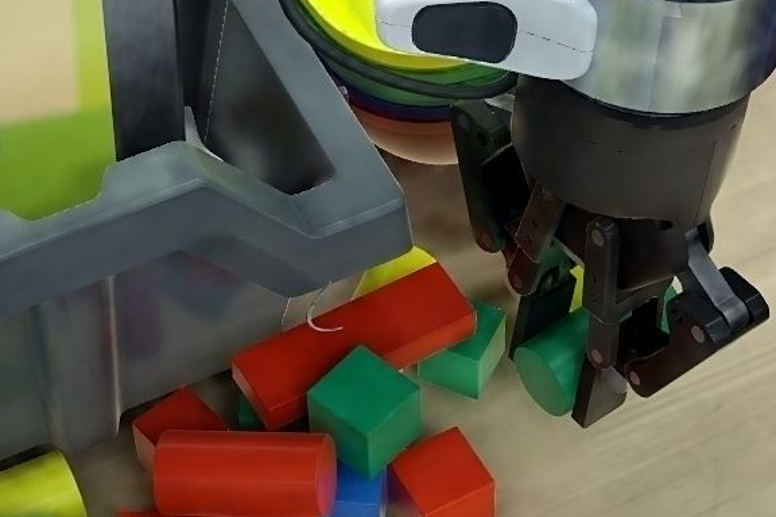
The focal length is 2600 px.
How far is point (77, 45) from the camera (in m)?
0.89
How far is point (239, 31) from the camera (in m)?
0.96
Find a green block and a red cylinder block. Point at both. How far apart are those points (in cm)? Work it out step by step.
Green block: pixel (350, 397), depth ≈ 92.4 cm
Red cylinder block: pixel (306, 469), depth ≈ 90.5 cm
Difference across the image ≈ 2.8 cm
Depth difference = 92.4 − 90.5 = 1.9 cm
Distance = √(difference across the image² + depth difference²) = √(2.8² + 1.9²) = 3.4 cm
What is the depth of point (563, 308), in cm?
95.0
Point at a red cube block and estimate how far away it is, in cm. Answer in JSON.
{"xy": [460, 508], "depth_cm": 93.8}
